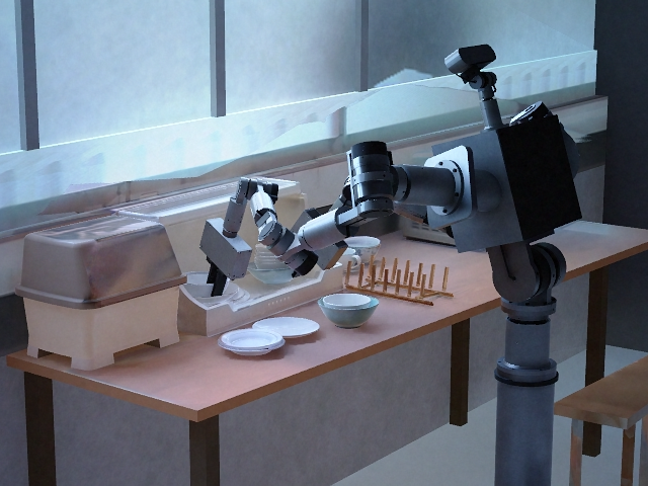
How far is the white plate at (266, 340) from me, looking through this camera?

approximately 3.47 m

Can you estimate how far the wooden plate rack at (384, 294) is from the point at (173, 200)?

approximately 0.60 m

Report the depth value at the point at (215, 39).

approximately 3.95 m

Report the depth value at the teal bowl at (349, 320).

approximately 3.60 m

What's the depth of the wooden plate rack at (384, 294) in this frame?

approximately 3.91 m

